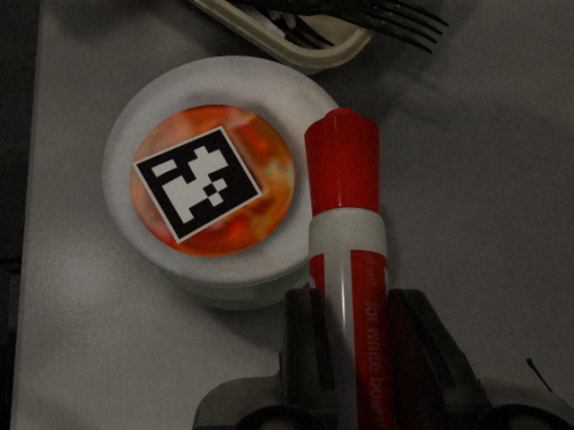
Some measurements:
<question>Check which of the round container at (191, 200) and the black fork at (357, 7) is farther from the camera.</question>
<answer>the black fork</answer>
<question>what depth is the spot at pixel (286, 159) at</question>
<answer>193 millimetres</answer>
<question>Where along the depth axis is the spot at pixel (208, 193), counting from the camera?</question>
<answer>186 millimetres</answer>
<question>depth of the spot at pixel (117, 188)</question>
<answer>195 millimetres</answer>
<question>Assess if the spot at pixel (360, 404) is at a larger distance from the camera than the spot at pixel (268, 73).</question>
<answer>nope</answer>
